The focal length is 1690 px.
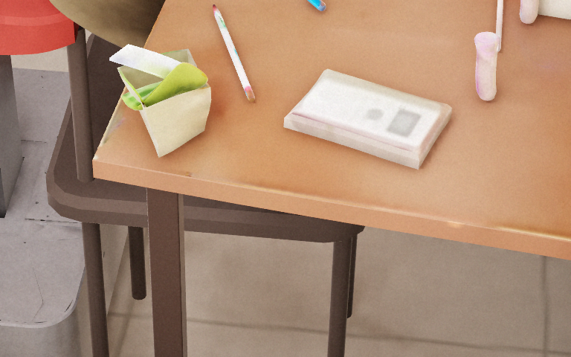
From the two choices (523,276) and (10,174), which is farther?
(523,276)

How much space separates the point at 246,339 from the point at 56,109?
16.64 inches

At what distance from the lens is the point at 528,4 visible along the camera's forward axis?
1.699 meters

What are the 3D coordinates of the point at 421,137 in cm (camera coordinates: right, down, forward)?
(12.6, -3.7, 156.0)

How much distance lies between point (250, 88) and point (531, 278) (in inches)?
39.32

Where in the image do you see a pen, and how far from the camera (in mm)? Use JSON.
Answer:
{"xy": [250, 93], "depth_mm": 1617}

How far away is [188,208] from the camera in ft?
6.314

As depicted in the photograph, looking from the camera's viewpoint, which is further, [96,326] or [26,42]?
[96,326]

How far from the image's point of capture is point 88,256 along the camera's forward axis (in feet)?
6.671

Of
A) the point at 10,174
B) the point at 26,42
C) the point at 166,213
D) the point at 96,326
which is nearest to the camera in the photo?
the point at 166,213

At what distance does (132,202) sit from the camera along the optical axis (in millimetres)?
1929

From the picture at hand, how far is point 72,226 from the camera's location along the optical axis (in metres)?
2.227

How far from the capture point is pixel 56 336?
6.947 ft

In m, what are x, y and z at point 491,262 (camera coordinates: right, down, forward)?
(0.308, 0.125, 2.532)

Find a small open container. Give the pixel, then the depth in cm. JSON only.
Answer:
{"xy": [167, 111], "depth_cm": 152.8}

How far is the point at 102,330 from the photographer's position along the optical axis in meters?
2.123

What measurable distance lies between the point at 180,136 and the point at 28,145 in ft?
2.722

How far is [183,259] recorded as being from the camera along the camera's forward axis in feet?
5.419

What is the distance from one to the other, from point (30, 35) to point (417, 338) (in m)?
0.880
